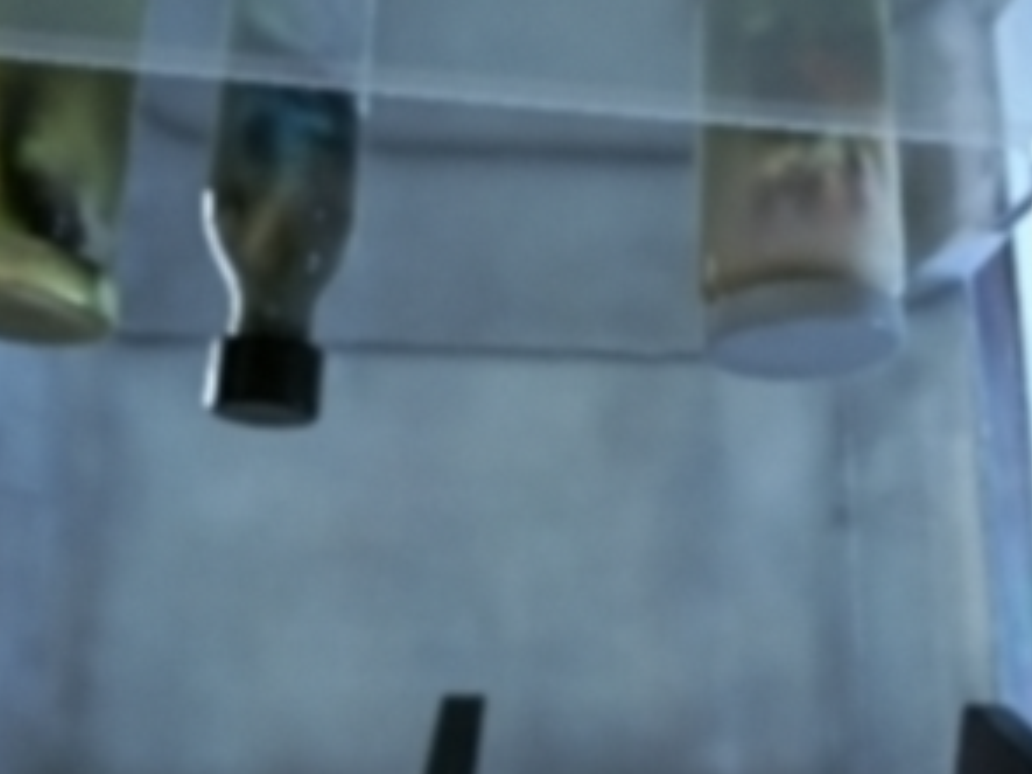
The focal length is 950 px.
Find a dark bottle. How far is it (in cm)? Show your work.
Location: (271, 187)
Opposite edges: (206, 203), (356, 218)
Apparent size = sqrt((356 - 206)^2 + (218 - 203)^2) = 151 px
Actual size ≈ 4.1 cm
Distance from the camera = focal length * actual size / apparent size = 950 * 4.1 / 151 = 25.8 cm
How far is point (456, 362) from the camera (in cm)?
41.7
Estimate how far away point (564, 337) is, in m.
0.418
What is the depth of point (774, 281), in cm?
28.3
